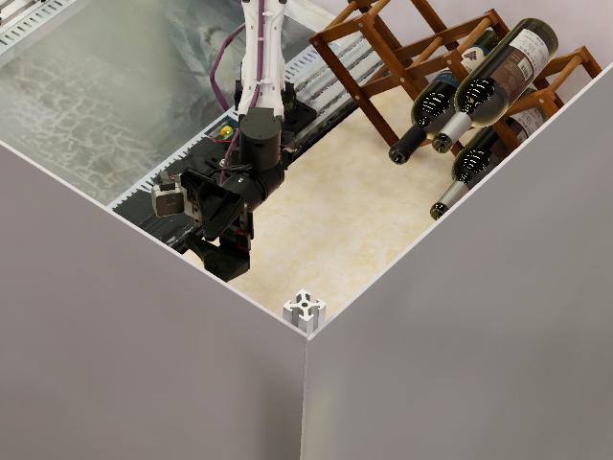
<question>i need the depth for the dark green wine bottle at (x=489, y=89)
Measure in m. Digits only.</question>
<answer>3.44</answer>
<question>The brown wooden wine rack at (x=427, y=46) or the surface at (x=425, y=261): which one is farther away from the camera?</question>
<answer>brown wooden wine rack at (x=427, y=46)</answer>
<question>Distance of the surface at (x=513, y=199) from the lens in m? Digits only.</question>
<answer>2.49</answer>
